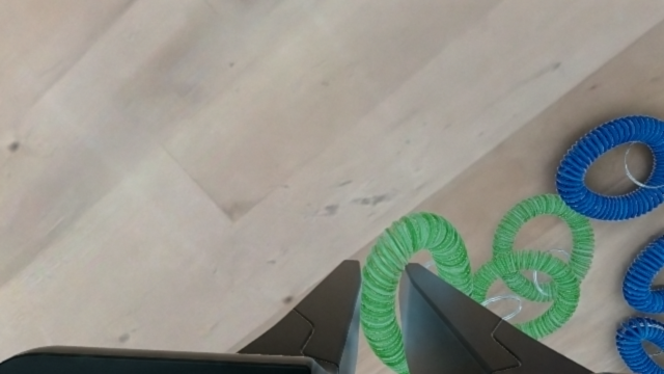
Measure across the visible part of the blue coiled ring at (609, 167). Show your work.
Physical size ≈ 4.2 cm
Opposite edges: (609, 121), (609, 221)
Size in pixels = 221 - 121 = 100 px
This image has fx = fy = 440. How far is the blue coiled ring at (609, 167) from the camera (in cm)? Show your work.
Distance = focal length · physical size / size in pixels = 440 · 4.2 / 100 = 18.5 cm
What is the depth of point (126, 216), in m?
0.20
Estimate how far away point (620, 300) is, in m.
0.21
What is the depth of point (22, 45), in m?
0.18
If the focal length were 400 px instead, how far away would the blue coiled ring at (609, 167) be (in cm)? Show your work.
Distance = focal length · physical size / size in pixels = 400 · 4.2 / 100 = 16.8 cm
